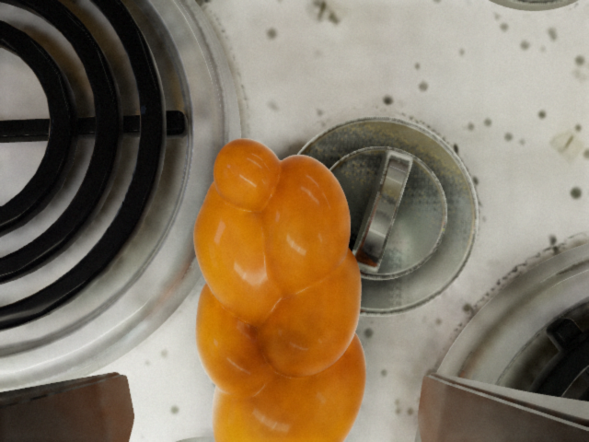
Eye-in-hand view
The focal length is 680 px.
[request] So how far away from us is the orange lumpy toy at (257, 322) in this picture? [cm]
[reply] 15.5 centimeters
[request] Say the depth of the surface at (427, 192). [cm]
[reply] 17.1 centimeters
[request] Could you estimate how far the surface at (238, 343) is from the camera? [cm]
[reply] 15.4 centimeters
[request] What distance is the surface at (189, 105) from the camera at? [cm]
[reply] 17.5 centimeters
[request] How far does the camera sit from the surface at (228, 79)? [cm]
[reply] 18.1 centimeters
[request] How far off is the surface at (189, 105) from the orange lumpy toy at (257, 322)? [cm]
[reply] 5.9 centimeters
